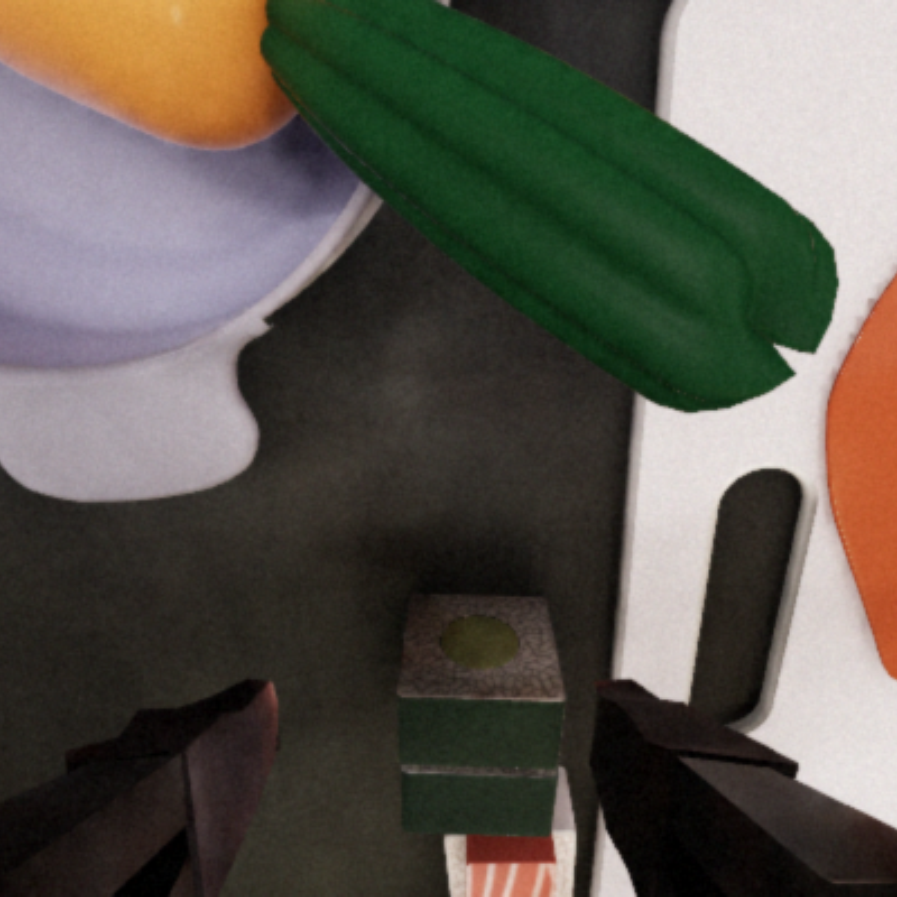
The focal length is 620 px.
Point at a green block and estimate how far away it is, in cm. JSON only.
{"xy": [507, 799], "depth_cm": 14.3}
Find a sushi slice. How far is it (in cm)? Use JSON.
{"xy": [449, 707], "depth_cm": 13.2}
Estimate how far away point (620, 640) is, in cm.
16.3
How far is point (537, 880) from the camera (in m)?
0.161
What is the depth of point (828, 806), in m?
0.062
